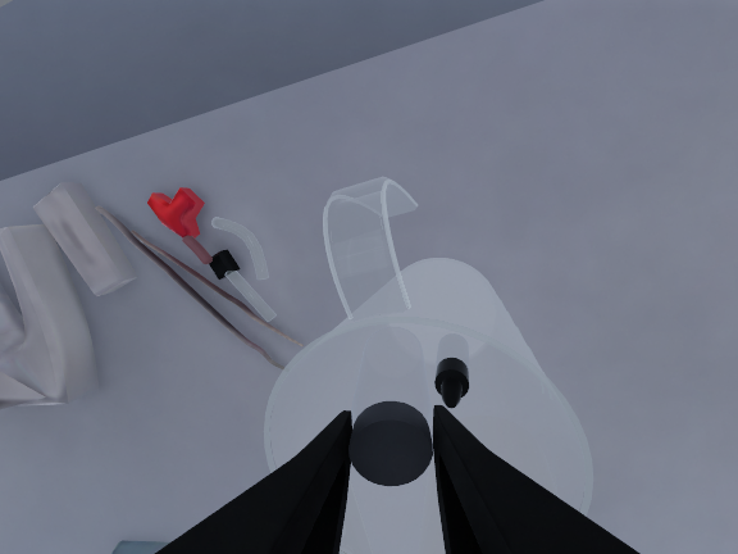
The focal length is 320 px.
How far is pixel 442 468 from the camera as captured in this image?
0.287ft

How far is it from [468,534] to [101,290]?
12.05 inches

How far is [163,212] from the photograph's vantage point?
23.8cm

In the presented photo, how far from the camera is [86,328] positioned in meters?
0.303

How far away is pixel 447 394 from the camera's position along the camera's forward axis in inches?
6.01

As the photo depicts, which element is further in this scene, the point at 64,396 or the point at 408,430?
the point at 64,396

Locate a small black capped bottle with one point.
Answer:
(450, 349)

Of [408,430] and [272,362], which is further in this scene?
[272,362]

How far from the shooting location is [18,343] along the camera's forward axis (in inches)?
12.02

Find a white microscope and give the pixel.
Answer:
(13, 362)

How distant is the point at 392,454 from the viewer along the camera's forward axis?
9.4cm

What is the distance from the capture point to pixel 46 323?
10.95 inches

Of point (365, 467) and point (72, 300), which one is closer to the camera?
point (365, 467)

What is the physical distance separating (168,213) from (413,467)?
232 mm

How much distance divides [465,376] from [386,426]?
85mm

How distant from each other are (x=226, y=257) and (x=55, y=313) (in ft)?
0.540

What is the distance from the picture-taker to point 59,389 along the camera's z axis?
11.52 inches

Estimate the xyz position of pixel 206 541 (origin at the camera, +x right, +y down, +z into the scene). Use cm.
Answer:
(-2.2, 3.8, 4.7)

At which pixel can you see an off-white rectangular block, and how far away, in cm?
[89,245], 26.0 cm

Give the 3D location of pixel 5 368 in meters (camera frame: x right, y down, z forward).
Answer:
(-0.308, 0.080, 0.303)
